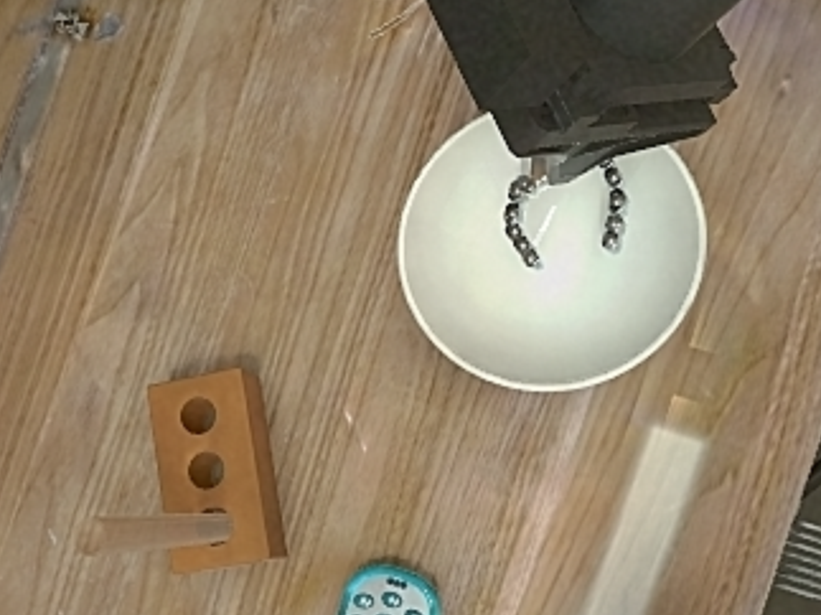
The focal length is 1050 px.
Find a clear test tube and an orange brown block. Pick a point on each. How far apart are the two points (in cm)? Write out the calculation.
Clear test tube: pixel (202, 527), depth ≈ 51.1 cm
Orange brown block: pixel (235, 430), depth ≈ 54.1 cm
Offset in the image plane ≈ 4.8 cm
Depth offset = 54.1 − 51.1 = 3.0 cm
Straight-line distance = √(offset in the image plane² + depth offset²) = √(4.8² + 3.0²) = 5.7 cm
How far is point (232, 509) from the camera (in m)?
0.54
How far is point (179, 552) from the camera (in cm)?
53.9
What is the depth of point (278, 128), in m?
0.60
